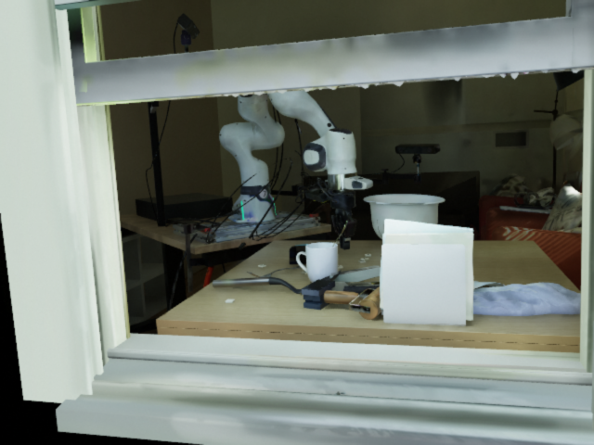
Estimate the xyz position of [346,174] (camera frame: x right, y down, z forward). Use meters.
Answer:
(0.143, -0.138, 1.561)

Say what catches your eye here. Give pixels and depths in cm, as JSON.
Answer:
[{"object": "white mug", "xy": [322, 256], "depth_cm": 134.5}, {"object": "mallet", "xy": [323, 291], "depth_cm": 118.6}, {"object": "napkin holder", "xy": [440, 278], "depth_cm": 103.9}]

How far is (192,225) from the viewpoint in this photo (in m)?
1.961

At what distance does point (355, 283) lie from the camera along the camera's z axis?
1.334 metres

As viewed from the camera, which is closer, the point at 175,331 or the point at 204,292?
the point at 175,331

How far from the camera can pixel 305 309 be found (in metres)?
1.192

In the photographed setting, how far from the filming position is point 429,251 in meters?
1.037

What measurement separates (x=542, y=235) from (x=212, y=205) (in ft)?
5.037

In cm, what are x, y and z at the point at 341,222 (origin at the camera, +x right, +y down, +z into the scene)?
(13.1, 0.1, 160.4)

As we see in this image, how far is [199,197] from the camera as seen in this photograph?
9.158 ft

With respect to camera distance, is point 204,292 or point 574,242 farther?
point 574,242

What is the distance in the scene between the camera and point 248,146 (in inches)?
81.89

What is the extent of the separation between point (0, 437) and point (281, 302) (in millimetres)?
721

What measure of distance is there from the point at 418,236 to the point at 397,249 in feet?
0.154

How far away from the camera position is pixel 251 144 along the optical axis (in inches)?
81.94

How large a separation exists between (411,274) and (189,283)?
1136 millimetres

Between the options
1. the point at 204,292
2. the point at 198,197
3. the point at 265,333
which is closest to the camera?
the point at 265,333

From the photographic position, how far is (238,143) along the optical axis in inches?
81.36
